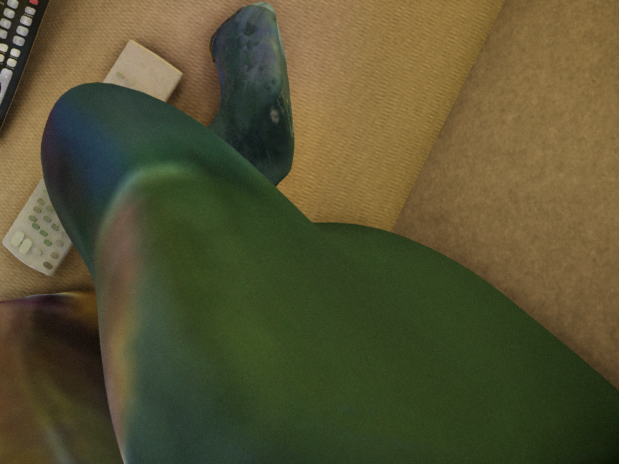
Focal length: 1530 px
Check which of the spot at (483,412) and the spot at (397,50) is farther from the camera. -> The spot at (397,50)
Which is nearest the camera out of the spot at (560,192) and the spot at (123,311)? -> The spot at (123,311)
I need the actual distance from the spot at (560,192) to the spot at (397,50), not the on-screen one. -> Approximately 0.17 metres
Estimate the distance between the camera and the spot at (357,57). -> Approximately 1.22 metres
Where along the depth axis is the spot at (63,66), counting from the camera? -> Approximately 1.22 metres
Give me the range from the camera to the spot at (73,350). -> Approximately 1.13 metres
